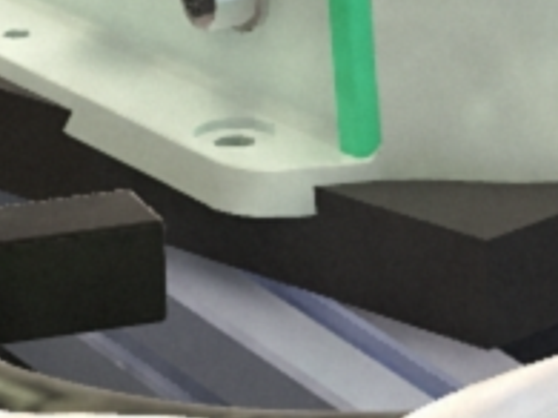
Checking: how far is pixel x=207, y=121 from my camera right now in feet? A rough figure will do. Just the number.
4
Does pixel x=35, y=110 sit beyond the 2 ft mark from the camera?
yep
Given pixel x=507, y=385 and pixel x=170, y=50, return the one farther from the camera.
pixel x=170, y=50
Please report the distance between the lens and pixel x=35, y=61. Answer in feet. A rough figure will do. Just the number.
4
